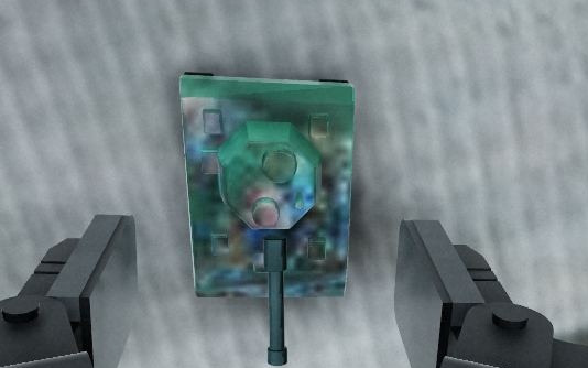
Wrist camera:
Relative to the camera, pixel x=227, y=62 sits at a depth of seventeen centimetres.
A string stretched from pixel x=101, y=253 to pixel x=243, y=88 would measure five centimetres.
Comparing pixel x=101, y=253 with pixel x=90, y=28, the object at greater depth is pixel x=90, y=28.
